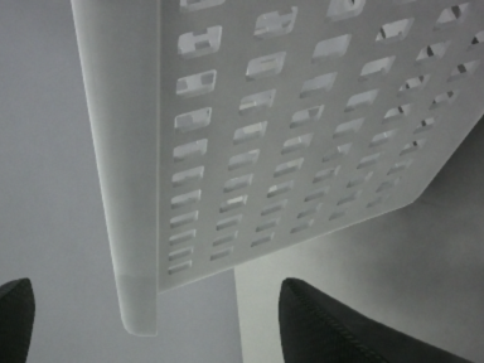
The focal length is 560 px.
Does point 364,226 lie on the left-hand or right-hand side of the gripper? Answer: From what I can see, right.
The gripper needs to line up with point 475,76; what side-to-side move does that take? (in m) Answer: About 0.08 m right.
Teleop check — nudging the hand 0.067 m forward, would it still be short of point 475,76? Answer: no
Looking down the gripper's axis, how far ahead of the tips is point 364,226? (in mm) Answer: About 94 mm along the axis.
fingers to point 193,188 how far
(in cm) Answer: Distance is 2 cm.
